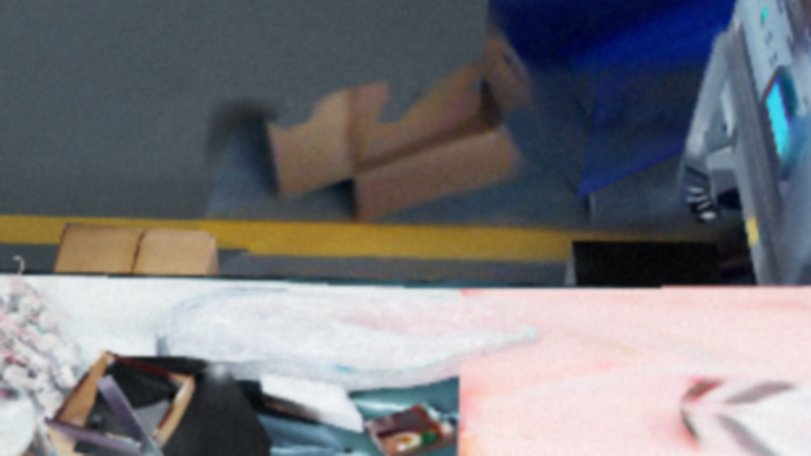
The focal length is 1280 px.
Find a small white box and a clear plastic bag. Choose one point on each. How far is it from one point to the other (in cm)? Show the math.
Small white box: at (334, 410), depth ≈ 182.6 cm
Clear plastic bag: at (353, 334), depth ≈ 187.3 cm
Offset across the image ≈ 11.2 cm
Depth offset = 187.3 - 182.6 = 4.7 cm
Distance = sqrt(offset across the image^2 + depth offset^2) = sqrt(11.2^2 + 4.7^2) = 12.1 cm
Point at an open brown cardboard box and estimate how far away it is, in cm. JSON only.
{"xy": [69, 425], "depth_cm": 168.7}
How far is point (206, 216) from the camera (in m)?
3.044
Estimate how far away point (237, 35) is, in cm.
340.8
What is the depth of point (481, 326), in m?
1.891
